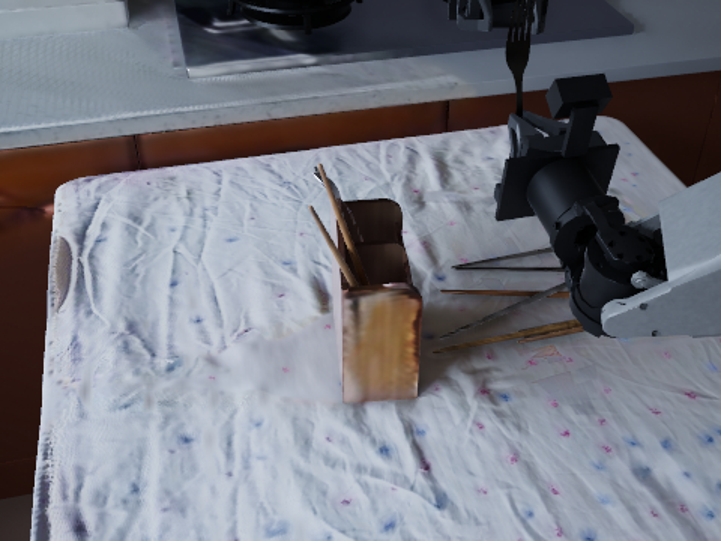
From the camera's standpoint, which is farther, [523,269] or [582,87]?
[523,269]

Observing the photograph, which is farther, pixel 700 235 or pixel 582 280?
pixel 582 280

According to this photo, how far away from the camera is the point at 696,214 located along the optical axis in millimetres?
621

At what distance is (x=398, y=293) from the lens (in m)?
0.762

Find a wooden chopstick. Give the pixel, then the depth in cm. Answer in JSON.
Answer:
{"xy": [323, 173], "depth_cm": 72.5}

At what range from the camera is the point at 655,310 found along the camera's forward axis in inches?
24.40

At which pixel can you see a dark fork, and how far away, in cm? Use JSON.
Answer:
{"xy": [518, 50], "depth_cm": 78.4}

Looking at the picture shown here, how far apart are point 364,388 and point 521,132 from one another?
280 mm

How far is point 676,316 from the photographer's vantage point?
2.036ft

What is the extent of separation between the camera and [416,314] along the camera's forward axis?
2.554 feet

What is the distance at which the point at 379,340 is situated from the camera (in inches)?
31.24

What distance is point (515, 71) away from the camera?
0.791m

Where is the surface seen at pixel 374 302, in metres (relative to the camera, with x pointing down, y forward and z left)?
(0.028, 0.766, -0.013)

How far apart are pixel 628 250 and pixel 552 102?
0.447 ft

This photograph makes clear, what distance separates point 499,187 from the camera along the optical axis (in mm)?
765

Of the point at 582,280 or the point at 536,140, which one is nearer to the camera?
the point at 582,280

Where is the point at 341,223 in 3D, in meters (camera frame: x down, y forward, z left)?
(-0.041, 0.757, 0.016)

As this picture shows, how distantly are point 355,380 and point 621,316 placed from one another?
28.3cm

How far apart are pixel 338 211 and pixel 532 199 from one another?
0.165 meters
